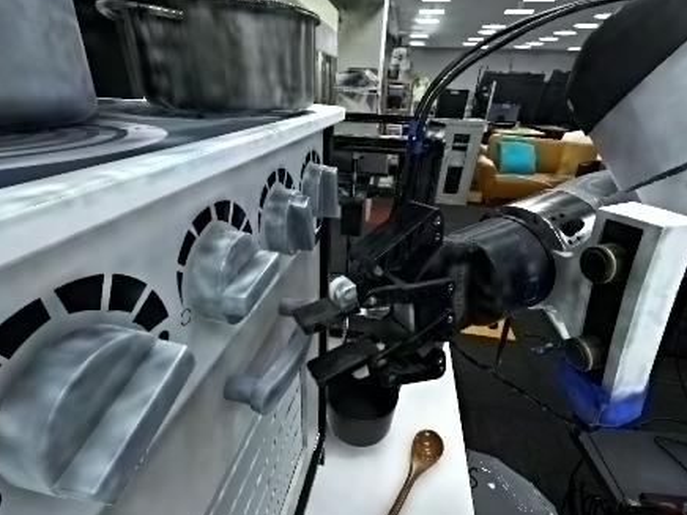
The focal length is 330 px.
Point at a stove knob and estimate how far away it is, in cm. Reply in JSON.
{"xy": [73, 394], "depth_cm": 7.2}
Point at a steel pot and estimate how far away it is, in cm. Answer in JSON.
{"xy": [189, 57], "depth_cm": 17.0}
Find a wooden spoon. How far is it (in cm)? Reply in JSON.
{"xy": [421, 460], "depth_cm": 53.6}
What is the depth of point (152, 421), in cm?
8.5
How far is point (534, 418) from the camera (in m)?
1.642
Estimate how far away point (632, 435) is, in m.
0.688
